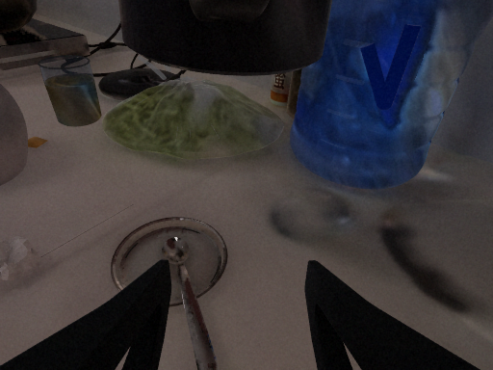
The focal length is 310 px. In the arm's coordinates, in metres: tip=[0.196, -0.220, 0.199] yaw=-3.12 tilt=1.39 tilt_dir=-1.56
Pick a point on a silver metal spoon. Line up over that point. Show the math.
Silver metal spoon: pixel (208, 357)
Going straight down, the gripper lands: below the image
Offset right in the image: about -0.015 m
Offset up in the image: about 0.021 m
Image right, in the arm's axes = (cos(yaw), sin(yaw)) = (cos(-3.12), sin(-3.12)) = (-1.000, -0.022)
Image up, in the arm's axes = (-sin(yaw), cos(yaw)) = (0.022, -1.000)
Move = offset right * image right + offset up * image up = -0.015 * (-1.000, -0.022) + 0.021 * (0.022, -1.000) = (0.015, -0.021) m
Target = tip + move = (0.196, -0.220) + (0.015, -0.021) = (0.211, -0.241) m
Length of the move = sqrt(0.015^2 + (-0.021)^2) = 0.026 m
Lined up to begin with (within 0.02 m)? 0.026 >= 0.02, so no
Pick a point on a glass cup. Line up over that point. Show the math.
Glass cup: pixel (73, 92)
Going straight down, the gripper lands: below the image
Offset right in the image: about -0.235 m
Offset up in the image: about 0.373 m
Image right, in the arm's axes = (cos(yaw), sin(yaw)) = (cos(-3.12), sin(-3.12)) = (-1.000, -0.022)
Image up, in the arm's axes = (-sin(yaw), cos(yaw)) = (0.022, -1.000)
Move = offset right * image right + offset up * image up = -0.235 * (-1.000, -0.022) + 0.373 * (0.022, -1.000) = (0.243, -0.368) m
Target = tip + move = (0.196, -0.220) + (0.243, -0.368) = (0.439, -0.588) m
Length of the move = sqrt(0.243^2 + (-0.368)^2) = 0.441 m
Lined up to begin with (within 0.02 m)? 0.441 >= 0.02, so no
